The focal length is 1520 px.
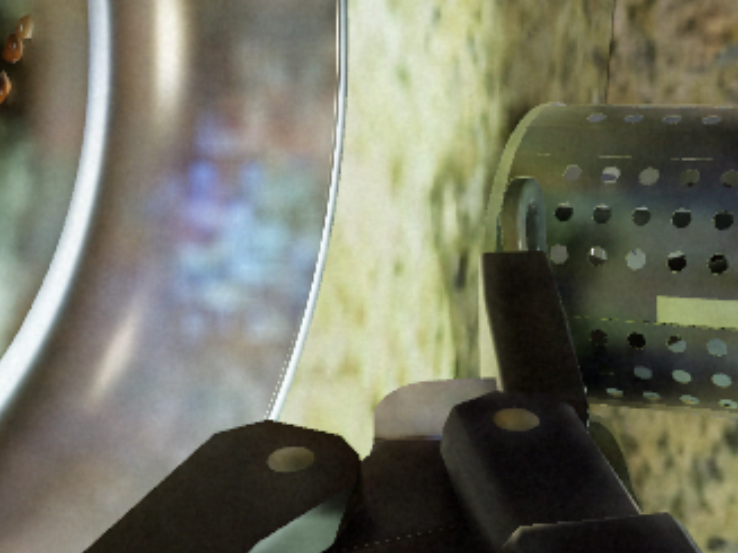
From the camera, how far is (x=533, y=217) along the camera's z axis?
53.3cm

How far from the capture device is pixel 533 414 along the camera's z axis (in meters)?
0.125

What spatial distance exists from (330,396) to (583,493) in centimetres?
36.4

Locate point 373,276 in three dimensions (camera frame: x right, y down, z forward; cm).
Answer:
(0.2, 0.0, 49.5)

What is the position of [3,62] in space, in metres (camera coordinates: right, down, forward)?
(-0.079, -0.046, 0.332)

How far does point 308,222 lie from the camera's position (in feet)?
1.200

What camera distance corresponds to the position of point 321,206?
366 mm

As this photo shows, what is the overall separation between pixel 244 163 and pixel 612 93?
1.103ft

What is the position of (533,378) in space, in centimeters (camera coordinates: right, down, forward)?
(1.5, 0.9, 13.6)

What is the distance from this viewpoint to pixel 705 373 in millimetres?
541

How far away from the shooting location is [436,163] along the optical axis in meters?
0.530

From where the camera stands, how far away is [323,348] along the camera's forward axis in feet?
1.540

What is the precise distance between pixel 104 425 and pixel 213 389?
1.02 inches

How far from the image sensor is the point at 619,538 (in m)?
0.100

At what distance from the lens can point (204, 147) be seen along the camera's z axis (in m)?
0.371
